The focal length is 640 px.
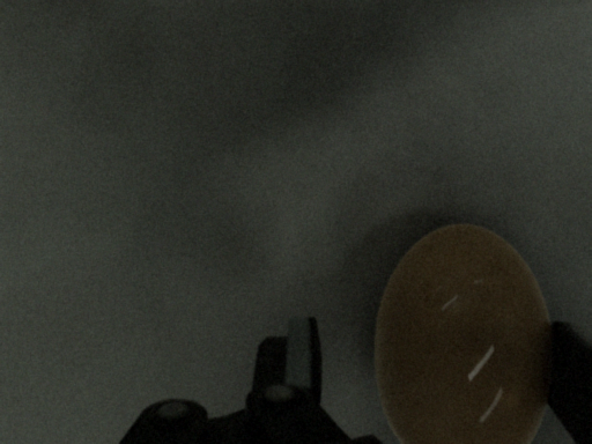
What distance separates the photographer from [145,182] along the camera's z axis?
0.181 m

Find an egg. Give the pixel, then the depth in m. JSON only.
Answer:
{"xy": [464, 360], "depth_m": 0.146}

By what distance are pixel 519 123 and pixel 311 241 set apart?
6.6 centimetres

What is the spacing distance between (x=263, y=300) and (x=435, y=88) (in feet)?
0.253

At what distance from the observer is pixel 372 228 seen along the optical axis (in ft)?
0.601

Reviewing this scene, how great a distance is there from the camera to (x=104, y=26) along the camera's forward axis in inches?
6.71

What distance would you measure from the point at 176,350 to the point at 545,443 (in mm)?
117

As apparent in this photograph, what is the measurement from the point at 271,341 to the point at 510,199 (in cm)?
8.0

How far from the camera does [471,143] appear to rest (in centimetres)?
17.6

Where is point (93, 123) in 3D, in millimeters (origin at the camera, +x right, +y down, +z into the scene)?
(-56, -27, 177)

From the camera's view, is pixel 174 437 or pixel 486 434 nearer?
pixel 174 437

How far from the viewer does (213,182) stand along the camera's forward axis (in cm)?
18.1

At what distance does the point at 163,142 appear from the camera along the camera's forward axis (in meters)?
0.178

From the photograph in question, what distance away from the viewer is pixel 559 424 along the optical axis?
19.8 centimetres

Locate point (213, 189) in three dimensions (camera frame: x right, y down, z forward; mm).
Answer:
(-23, -9, 181)

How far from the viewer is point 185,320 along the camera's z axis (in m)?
0.192

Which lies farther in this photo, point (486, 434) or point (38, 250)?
point (38, 250)

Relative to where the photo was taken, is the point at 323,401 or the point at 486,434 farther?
the point at 323,401
